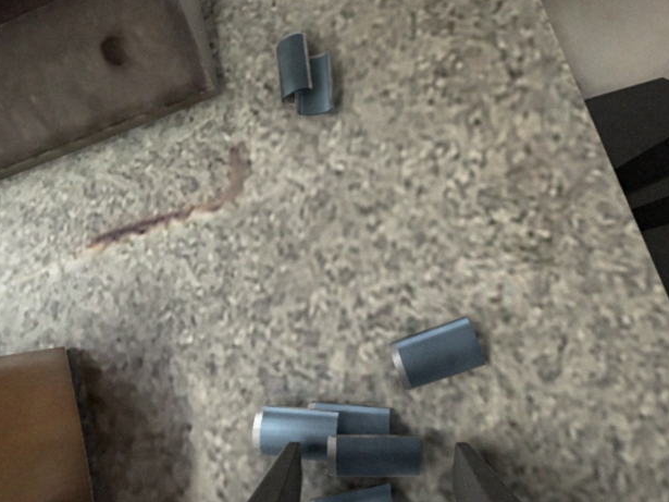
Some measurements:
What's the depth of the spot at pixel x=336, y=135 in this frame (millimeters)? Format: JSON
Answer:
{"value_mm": 107}
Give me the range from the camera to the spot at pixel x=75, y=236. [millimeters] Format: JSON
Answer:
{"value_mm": 126}
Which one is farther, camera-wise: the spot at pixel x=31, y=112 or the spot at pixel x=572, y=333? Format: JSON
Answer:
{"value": "spot at pixel x=31, y=112"}
